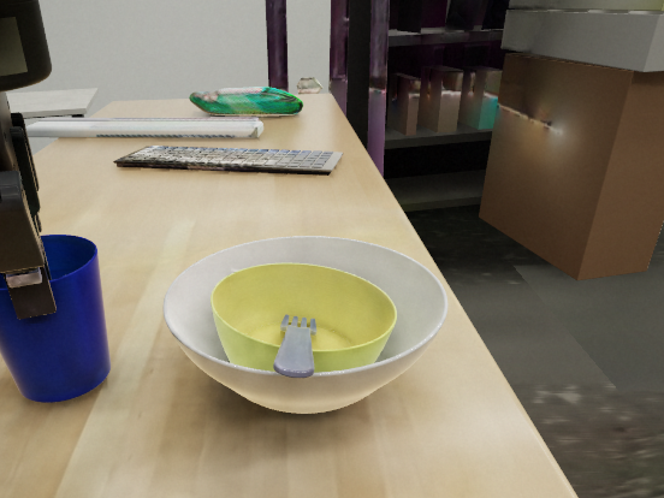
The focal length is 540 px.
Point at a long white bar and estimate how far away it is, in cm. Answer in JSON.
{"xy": [148, 124], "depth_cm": 106.2}
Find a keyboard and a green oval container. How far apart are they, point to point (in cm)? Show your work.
Keyboard: at (242, 162), depth ≈ 84.4 cm
Green oval container: at (250, 100), depth ≈ 117.4 cm
Offset in the image plane ≈ 22.7 cm
Depth offset = 117.4 − 84.4 = 33.0 cm
Distance = √(offset in the image plane² + depth offset²) = √(22.7² + 33.0²) = 40.1 cm
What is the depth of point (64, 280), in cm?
32.3
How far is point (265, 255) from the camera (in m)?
0.410
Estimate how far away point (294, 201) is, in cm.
71.3
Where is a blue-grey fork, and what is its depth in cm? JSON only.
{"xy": [300, 347], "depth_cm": 27.1}
